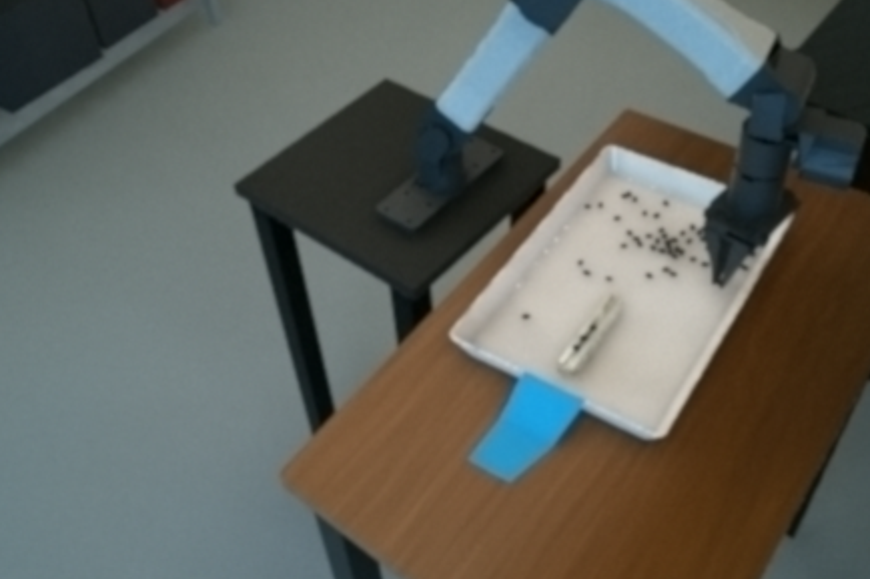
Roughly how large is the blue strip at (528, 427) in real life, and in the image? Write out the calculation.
Physical size ~ 11.1 cm
Opposite edges: (499, 474), (555, 385)
Apparent size = sqrt((555 - 499)**2 + (474 - 385)**2) = 105 px
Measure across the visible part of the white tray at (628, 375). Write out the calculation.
Physical size ~ 26.0 cm
Opposite edges: (537, 229), (721, 337)
Apparent size = sqrt((721 - 537)**2 + (337 - 229)**2) = 213 px
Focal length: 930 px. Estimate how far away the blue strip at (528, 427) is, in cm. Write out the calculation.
Depth = focal length * physical size / apparent size = 930 * 11.1 / 105 = 98.3 cm
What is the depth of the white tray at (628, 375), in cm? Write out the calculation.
Depth = focal length * physical size / apparent size = 930 * 26.0 / 213 = 113.5 cm
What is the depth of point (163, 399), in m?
1.949
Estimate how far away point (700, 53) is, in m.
0.933
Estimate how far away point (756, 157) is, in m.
0.981
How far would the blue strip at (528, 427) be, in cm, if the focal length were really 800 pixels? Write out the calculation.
Depth = focal length * physical size / apparent size = 800 * 11.1 / 105 = 84.6 cm
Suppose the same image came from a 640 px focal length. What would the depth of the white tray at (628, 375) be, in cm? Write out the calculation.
Depth = focal length * physical size / apparent size = 640 * 26.0 / 213 = 78.1 cm
